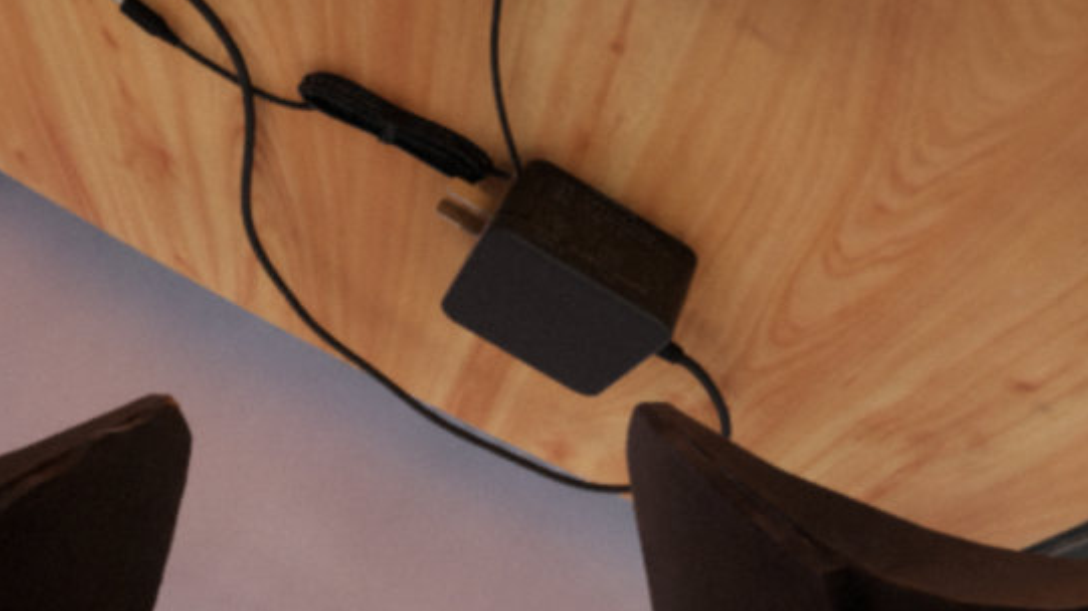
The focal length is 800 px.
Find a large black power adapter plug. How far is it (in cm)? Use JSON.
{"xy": [626, 304], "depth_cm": 22.0}
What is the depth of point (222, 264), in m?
0.400
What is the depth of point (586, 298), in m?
0.226
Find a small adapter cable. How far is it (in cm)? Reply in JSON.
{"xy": [360, 109], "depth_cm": 24.5}
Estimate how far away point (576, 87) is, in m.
0.209
